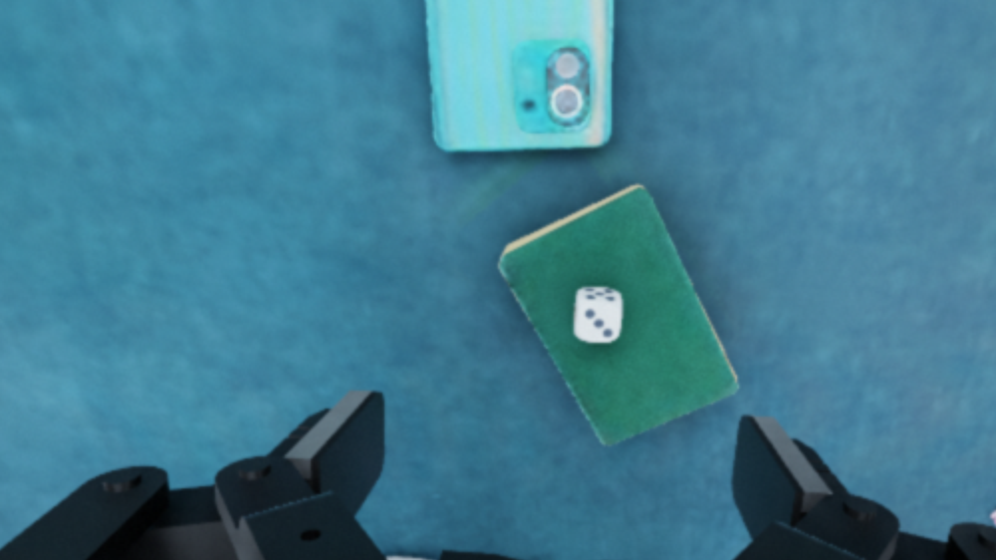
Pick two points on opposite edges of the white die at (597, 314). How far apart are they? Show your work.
Real size: about 2.2 cm
Opposite edges: (597, 286), (597, 342)
Apparent size = 342 - 286 = 56 px
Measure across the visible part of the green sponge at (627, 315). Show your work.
Real size: about 6.6 cm
Opposite edges: (549, 353), (692, 285)
Apparent size = sqrt((692 - 549)^2 + (353 - 285)^2) = 158 px
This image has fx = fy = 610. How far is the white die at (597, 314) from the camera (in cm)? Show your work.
Depth = focal length * real size / apparent size = 610 * 2.2 / 56 = 24.0 cm
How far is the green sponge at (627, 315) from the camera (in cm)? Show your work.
Depth = focal length * real size / apparent size = 610 * 6.6 / 158 = 25.5 cm
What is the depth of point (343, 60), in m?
0.241
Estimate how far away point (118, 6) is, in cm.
23.4
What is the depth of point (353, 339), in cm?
28.9
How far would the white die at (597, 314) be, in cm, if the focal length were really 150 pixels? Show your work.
Depth = focal length * real size / apparent size = 150 * 2.2 / 56 = 5.9 cm
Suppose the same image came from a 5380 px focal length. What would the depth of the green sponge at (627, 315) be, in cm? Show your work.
Depth = focal length * real size / apparent size = 5380 * 6.6 / 158 = 224.7 cm
